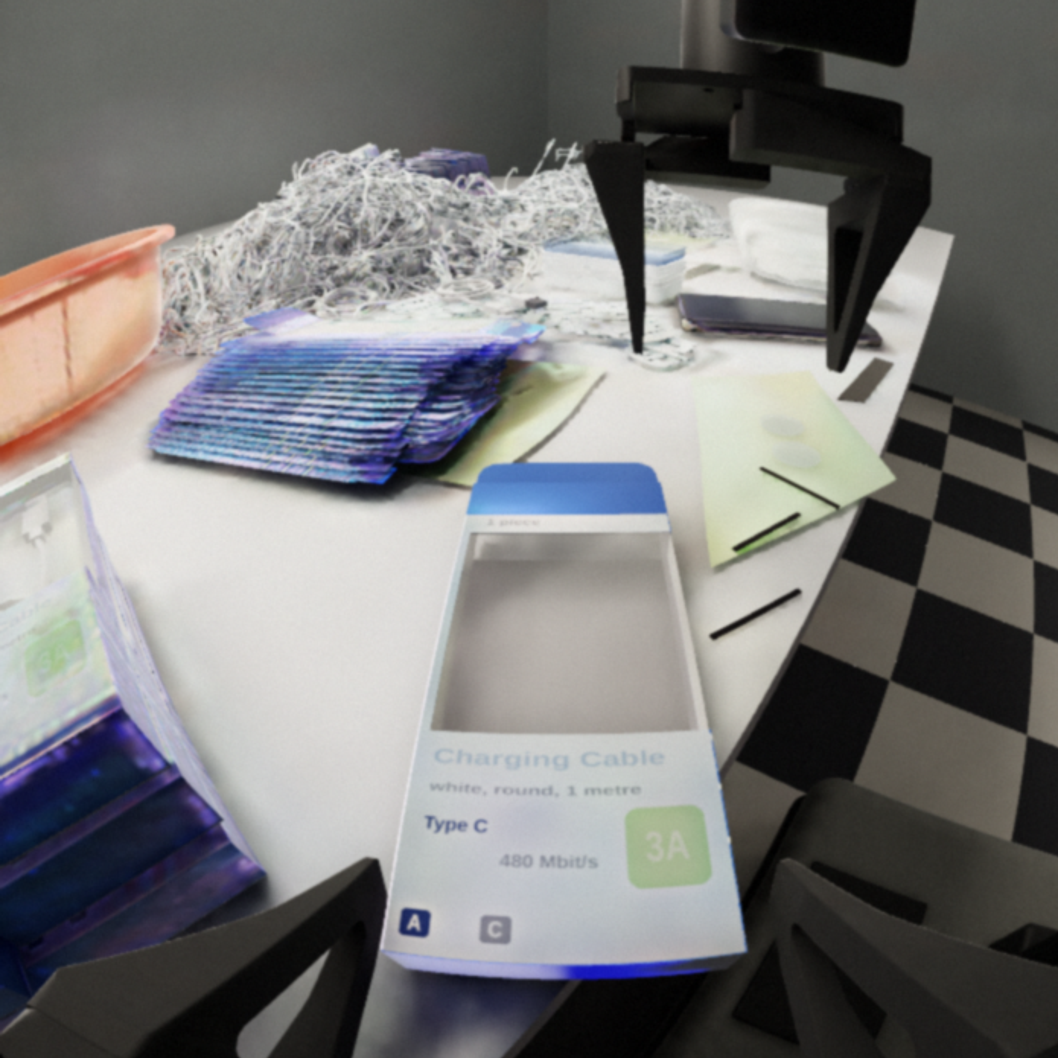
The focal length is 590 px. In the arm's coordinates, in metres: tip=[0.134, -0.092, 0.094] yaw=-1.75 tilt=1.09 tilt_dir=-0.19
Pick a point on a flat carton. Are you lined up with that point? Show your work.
Flat carton: pixel (286, 328)
Where the gripper would land if lowered straight down: (578, 908)
Error right in the image ≈ -0.206 m
Error up in the image ≈ 0.329 m
Image right, in the arm's axes = (cos(yaw), sin(yaw)) = (cos(-1.75), sin(-1.75)) = (-0.178, -0.984)
Image up, in the arm's axes = (-sin(yaw), cos(yaw)) = (0.984, -0.178)
Move = error right · image right + error up · image up = -0.206 · (-0.178, -0.984) + 0.329 · (0.984, -0.178) = (0.360, 0.144) m
Goal = tip + move = (0.134, -0.092) + (0.360, 0.144) = (0.494, 0.052) m
Distance to move = √(0.360² + 0.144²) = 0.388 m
Lined up (within 0.02 m)? 0.388 ≥ 0.02, so no
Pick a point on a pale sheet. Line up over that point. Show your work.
Pale sheet: pixel (737, 519)
Where the gripper would land if lowered straight down: (578, 908)
Error right in the image ≈ 0.064 m
Error up in the image ≈ 0.148 m
Image right, in the arm's axes = (cos(yaw), sin(yaw)) = (cos(-1.75), sin(-1.75)) = (-0.178, -0.984)
Image up, in the arm's axes = (-sin(yaw), cos(yaw)) = (0.984, -0.178)
Move = error right · image right + error up · image up = 0.064 · (-0.178, -0.984) + 0.148 · (0.984, -0.178) = (0.134, -0.089) m
Goal = tip + move = (0.134, -0.092) + (0.134, -0.089) = (0.268, -0.181) m
Distance to move = √(0.134² + (-0.089)²) = 0.161 m
Lined up before the move (within 0.02 m)? 0.161 ≥ 0.02, so no
